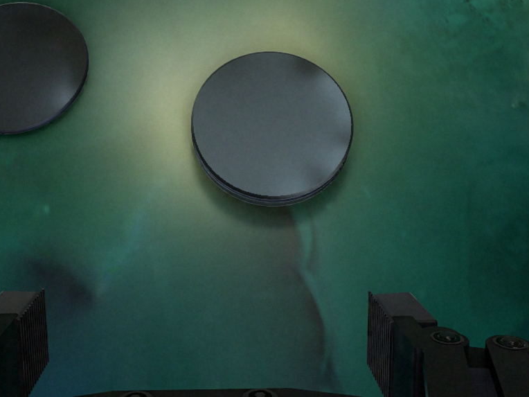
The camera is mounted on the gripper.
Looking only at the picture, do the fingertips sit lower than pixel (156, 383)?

no

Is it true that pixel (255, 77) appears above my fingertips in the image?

yes

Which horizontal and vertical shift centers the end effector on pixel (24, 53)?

left: 8 cm, up: 6 cm

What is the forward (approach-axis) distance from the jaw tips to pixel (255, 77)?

~12 cm

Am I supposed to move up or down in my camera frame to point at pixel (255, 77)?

up

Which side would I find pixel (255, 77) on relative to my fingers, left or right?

right

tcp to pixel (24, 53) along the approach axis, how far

~14 cm

